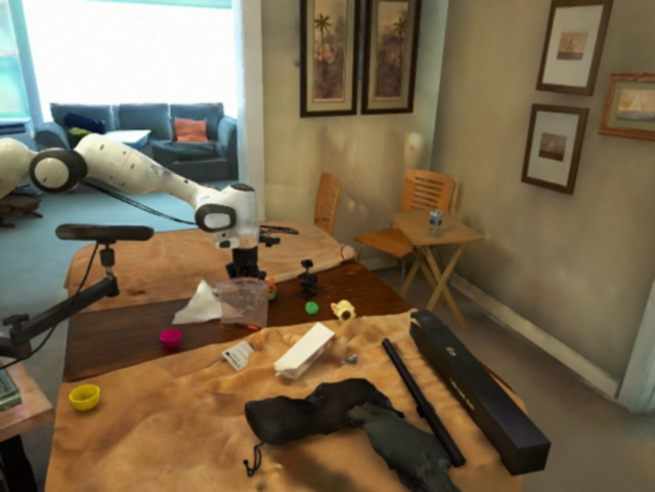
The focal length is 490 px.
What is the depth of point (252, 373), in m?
1.164
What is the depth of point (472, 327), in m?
2.913
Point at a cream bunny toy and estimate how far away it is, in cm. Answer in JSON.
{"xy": [344, 310], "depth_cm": 142.9}
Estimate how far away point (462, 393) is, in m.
1.113
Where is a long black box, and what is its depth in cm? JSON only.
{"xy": [522, 449], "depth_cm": 92.1}
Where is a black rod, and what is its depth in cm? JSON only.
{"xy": [424, 411], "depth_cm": 108.0}
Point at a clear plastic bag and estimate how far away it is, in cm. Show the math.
Pixel: (245, 308)
Edges: (221, 303), (267, 303)
Size in the image = 267 - 221 = 46 px
Physical size ≈ 13.2 cm
Distance from the camera = focal length · physical size / size in the image = 490 · 13.2 / 46 = 140.6 cm
